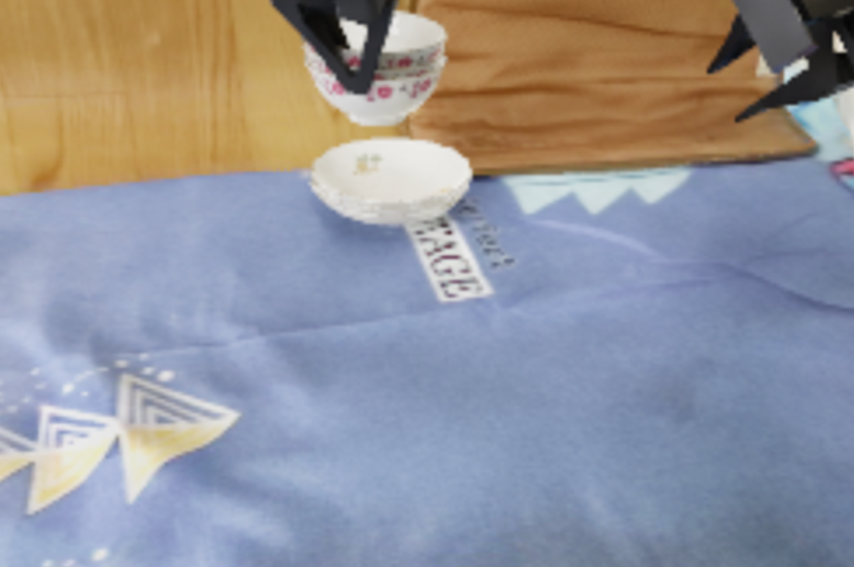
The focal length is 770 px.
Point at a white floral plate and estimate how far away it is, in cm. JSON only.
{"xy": [425, 173], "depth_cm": 57.9}
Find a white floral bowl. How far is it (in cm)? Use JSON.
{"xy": [397, 103], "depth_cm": 47.5}
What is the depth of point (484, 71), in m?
0.65
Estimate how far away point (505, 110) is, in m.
0.67
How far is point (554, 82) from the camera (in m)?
0.67
